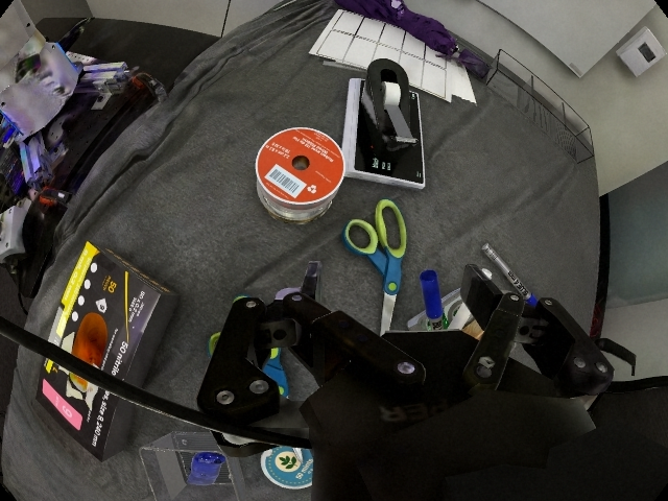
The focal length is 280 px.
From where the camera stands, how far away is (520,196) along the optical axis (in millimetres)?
425

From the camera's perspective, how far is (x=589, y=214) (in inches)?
18.25

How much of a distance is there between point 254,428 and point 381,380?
1.50 inches

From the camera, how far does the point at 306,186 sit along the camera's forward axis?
289 mm

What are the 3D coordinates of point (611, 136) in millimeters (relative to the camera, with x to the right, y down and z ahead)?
(800, -330, 475)

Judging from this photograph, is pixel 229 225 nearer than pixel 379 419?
No

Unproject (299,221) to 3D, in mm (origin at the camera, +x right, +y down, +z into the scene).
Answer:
(-43, -35, 341)

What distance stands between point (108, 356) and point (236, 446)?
27.1 centimetres

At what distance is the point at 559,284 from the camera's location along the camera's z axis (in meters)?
0.398

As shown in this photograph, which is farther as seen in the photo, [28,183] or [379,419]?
[28,183]

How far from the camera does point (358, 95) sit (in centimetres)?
39.7

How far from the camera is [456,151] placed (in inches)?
16.56

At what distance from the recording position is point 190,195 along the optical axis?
0.335 metres

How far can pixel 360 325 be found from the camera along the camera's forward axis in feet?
0.297

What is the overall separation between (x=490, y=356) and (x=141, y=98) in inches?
22.25

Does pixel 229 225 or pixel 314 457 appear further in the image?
pixel 229 225

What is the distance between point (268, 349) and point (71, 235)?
40.3cm
